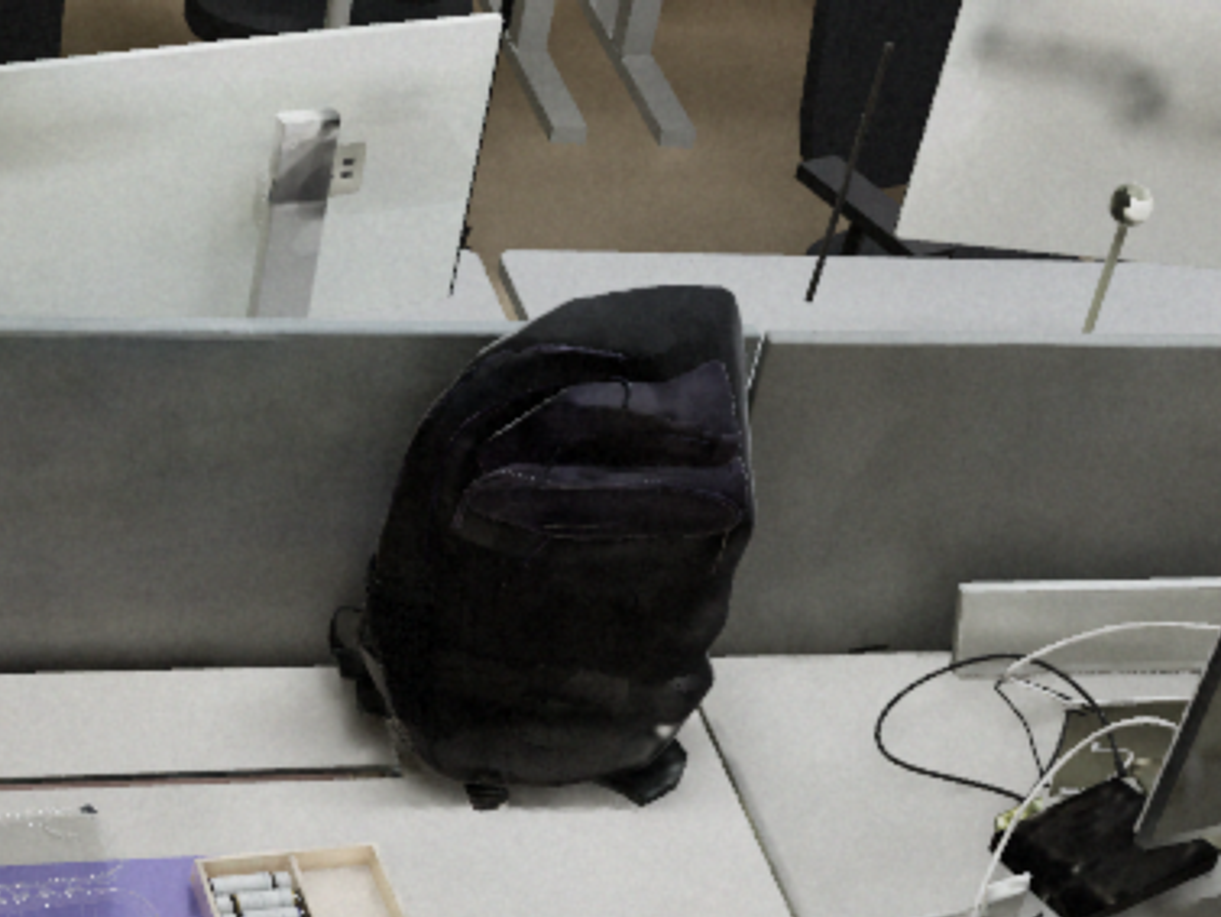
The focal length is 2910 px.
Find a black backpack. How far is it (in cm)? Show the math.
Position in the image: (513, 581)
Edges: (470, 806), (643, 288)
Size in pixels = √((643 − 470)² + (806 − 288)²) = 546 px
Actual size ≈ 53.7 cm
Distance from the camera = focal length × actual size ÷ size in pixels = 2910 × 53.7 ÷ 546 = 286.2 cm
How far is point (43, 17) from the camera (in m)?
3.950
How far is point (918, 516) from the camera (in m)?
3.078
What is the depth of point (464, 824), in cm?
283.4
